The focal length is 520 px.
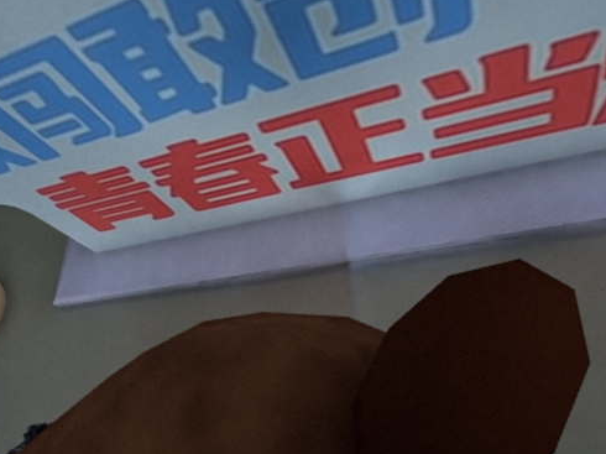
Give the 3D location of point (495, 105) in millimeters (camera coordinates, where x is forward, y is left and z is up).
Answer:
(242, -87, 55)

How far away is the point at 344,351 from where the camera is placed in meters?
0.060

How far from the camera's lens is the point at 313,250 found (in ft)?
1.030

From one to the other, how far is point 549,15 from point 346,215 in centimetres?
15.2

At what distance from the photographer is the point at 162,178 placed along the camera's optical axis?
0.976 ft

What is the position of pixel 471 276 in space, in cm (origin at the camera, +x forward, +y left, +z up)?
(5.0, -1.6, -0.5)

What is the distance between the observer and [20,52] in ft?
0.698

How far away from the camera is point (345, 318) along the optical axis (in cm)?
7.6

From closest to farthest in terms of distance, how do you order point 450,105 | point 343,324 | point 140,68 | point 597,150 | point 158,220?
point 343,324, point 140,68, point 450,105, point 597,150, point 158,220

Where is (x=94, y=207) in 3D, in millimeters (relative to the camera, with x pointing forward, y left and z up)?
(328, 134, 13)

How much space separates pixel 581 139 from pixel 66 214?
305 millimetres

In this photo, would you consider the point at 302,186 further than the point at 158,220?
No

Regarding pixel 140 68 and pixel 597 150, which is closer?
pixel 140 68

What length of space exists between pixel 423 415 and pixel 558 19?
7.92 inches

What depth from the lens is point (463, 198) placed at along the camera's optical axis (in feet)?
0.951

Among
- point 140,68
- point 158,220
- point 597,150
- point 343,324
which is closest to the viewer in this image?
point 343,324

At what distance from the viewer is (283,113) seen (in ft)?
0.809

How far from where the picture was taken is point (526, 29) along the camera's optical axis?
0.668ft

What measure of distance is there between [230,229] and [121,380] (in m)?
0.286

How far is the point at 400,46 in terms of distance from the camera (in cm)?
21.1

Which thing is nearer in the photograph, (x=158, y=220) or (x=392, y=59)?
(x=392, y=59)

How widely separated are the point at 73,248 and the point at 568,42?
358 mm

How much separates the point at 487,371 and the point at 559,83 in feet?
0.729
